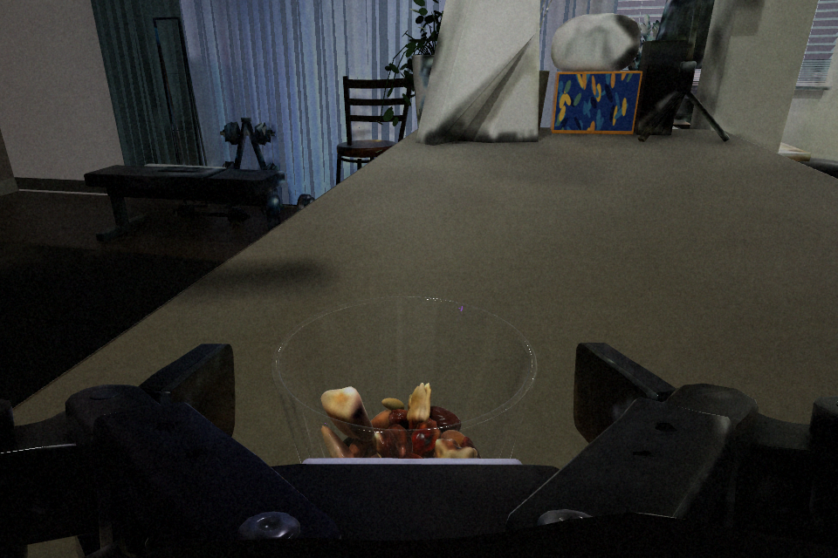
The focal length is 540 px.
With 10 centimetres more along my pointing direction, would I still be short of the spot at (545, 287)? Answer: yes
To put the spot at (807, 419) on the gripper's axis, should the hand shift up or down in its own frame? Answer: down
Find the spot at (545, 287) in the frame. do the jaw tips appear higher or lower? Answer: lower
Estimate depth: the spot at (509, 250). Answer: 47.1 centimetres
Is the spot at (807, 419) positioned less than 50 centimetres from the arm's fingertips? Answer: yes
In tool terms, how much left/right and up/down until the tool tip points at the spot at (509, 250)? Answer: 10.0 centimetres right, 0.2 centimetres up
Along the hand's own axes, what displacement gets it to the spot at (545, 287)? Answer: 11.0 centimetres right, 1.8 centimetres down, 25.0 centimetres forward
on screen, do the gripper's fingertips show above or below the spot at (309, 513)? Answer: above
